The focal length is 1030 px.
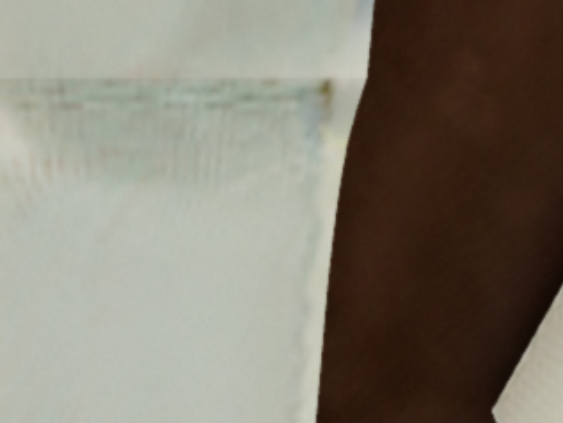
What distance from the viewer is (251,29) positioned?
0.119m

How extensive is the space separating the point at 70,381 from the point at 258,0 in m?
0.061

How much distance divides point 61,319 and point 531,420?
0.106m

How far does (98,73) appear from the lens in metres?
0.117

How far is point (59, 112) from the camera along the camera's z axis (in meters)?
0.122

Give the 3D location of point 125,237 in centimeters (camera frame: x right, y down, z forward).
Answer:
(-2.1, 0.3, 13.6)

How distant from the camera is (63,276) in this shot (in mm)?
137

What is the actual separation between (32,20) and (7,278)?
0.127 feet

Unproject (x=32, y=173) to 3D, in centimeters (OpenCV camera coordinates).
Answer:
(-3.2, -0.5, 12.9)

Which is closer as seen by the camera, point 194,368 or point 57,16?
point 57,16

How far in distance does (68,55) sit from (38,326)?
0.139ft

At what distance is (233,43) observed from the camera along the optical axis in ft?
0.390

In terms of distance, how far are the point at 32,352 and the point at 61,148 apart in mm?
32

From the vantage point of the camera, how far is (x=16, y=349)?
141 millimetres

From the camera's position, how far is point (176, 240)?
0.138 metres

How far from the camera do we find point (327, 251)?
0.142m

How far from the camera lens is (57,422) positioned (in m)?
0.146

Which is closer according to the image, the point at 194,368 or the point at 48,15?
the point at 48,15

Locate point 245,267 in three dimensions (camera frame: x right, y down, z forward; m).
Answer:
(-0.005, 0.008, 0.141)

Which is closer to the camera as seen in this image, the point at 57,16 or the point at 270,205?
the point at 57,16
